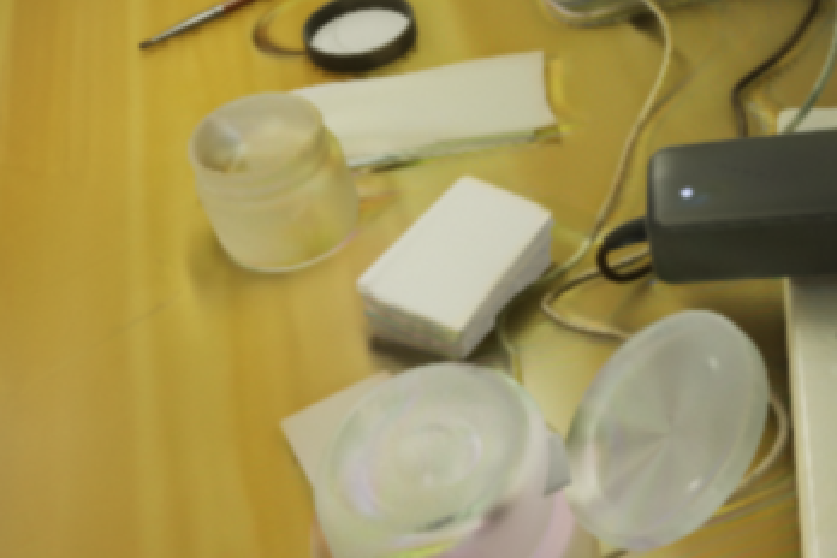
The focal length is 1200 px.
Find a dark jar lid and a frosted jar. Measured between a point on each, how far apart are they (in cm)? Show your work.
Dark jar lid: pixel (364, 42), depth ≈ 54.5 cm
Frosted jar: pixel (280, 205), depth ≈ 42.1 cm
Offset across the image ≈ 7.2 cm
Depth offset = 54.5 - 42.1 = 12.4 cm
Distance = √(offset across the image² + depth offset²) = √(7.2² + 12.4²) = 14.3 cm
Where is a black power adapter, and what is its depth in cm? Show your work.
Position in the image: (729, 234)
Edge pixels: (741, 137), (750, 278)
Size in the image = √((750 - 741)² + (278 - 137)²) = 141 px
True size ≈ 4.4 cm
Depth = focal length · true size / size in the image = 1200 · 4.4 / 141 = 37.4 cm
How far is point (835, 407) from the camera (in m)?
0.332
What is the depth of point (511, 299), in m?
0.411
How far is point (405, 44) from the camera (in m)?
0.533
